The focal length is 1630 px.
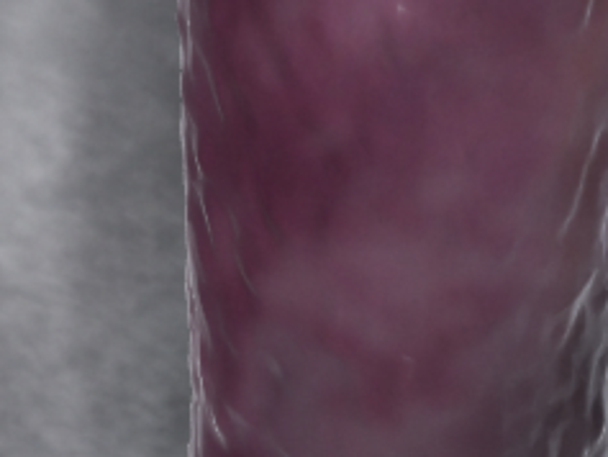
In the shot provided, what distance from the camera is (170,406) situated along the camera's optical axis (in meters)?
0.169

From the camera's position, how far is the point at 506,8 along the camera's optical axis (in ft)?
0.342

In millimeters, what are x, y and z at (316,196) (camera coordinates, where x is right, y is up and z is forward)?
(1, 2, 113)

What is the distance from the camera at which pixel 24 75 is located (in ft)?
0.484

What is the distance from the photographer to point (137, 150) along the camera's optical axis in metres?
0.151

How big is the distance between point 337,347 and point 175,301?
0.045 m

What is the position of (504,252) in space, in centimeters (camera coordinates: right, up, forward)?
(1.4, -0.2, 11.5)

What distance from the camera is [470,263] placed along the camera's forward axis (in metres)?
0.115

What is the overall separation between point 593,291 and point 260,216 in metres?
0.028

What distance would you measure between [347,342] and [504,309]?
0.012m

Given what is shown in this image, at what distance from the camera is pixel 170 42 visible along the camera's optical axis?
0.145 meters

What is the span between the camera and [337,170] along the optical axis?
4.37 inches

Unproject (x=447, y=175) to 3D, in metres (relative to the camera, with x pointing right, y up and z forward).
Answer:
(0.010, 0.004, 0.110)

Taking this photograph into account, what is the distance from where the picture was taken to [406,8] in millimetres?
103

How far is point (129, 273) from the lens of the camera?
0.160 meters
